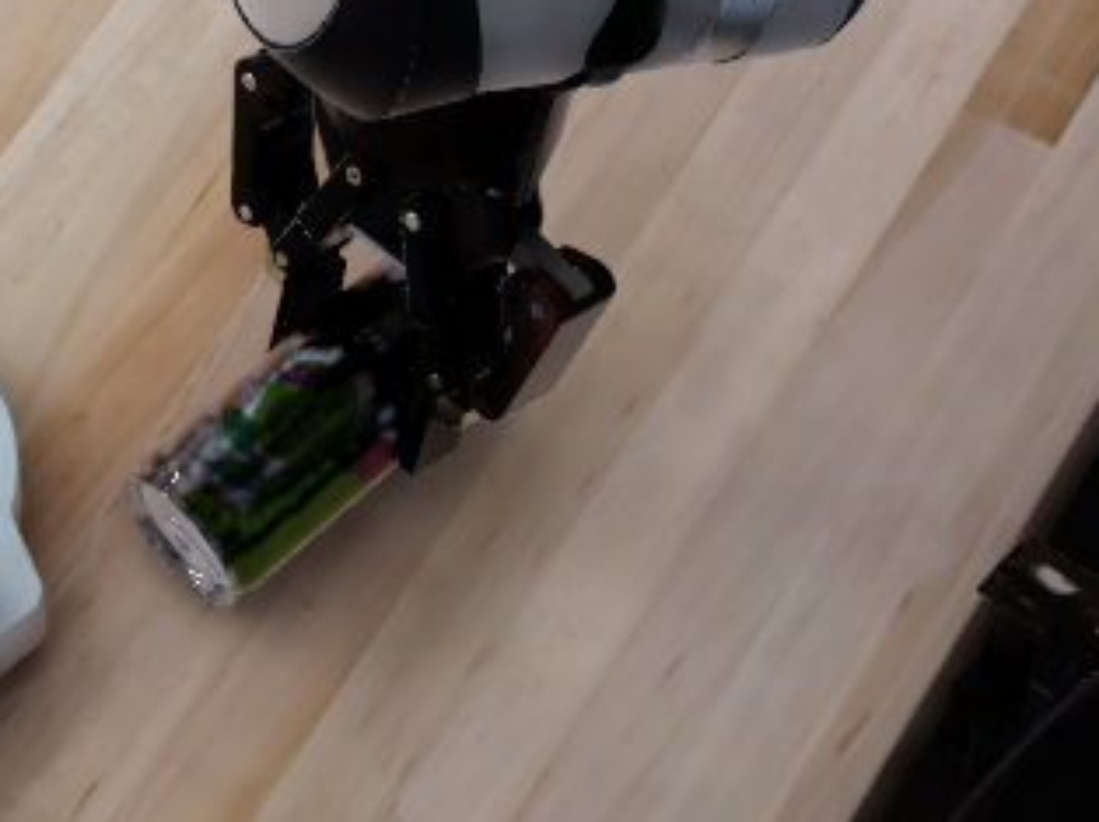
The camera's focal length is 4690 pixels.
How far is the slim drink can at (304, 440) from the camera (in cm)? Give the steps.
Physical size ≈ 5.2 cm
Edge pixels: (245, 371), (354, 500)
Apparent size = sqrt((354 - 245)^2 + (500 - 371)^2) = 169 px
Depth = focal length * physical size / apparent size = 4690 * 5.2 / 169 = 144.3 cm
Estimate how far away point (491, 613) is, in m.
1.467
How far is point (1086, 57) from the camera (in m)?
1.566
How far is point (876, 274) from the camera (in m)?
1.525
